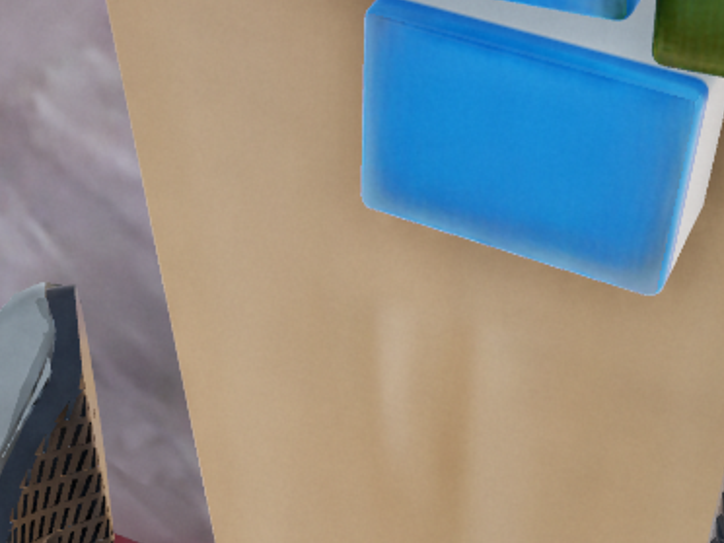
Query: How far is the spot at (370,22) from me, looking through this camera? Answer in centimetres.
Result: 17.8 cm
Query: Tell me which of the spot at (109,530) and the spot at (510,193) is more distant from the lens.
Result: the spot at (510,193)
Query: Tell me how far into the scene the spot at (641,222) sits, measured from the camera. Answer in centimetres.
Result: 17.8 cm
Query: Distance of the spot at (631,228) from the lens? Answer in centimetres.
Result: 17.9 cm
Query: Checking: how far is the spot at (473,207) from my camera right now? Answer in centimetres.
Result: 18.8 cm
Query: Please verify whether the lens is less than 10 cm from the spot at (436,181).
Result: no
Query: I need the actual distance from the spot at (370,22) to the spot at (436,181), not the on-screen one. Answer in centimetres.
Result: 2.3 cm
